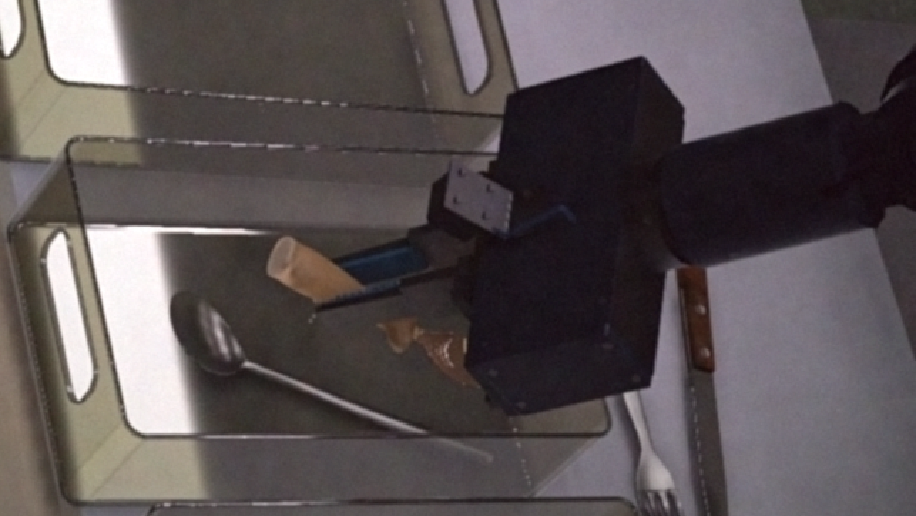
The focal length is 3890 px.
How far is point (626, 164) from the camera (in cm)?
175.3
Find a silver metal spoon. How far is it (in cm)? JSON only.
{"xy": [191, 321], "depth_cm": 184.2}
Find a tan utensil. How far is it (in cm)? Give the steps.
Pixel: (299, 258)
Opposite edges: (272, 251), (343, 293)
Size in the image = √((343 − 272)² + (293 − 251)²) = 82 px
Physical size ≈ 3.9 cm
Distance = focal length × physical size ÷ size in the image = 3890 × 3.9 ÷ 82 = 185.0 cm
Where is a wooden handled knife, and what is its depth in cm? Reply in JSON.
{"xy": [698, 304], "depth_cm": 199.8}
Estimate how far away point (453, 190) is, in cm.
175.7
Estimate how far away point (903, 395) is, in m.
2.04
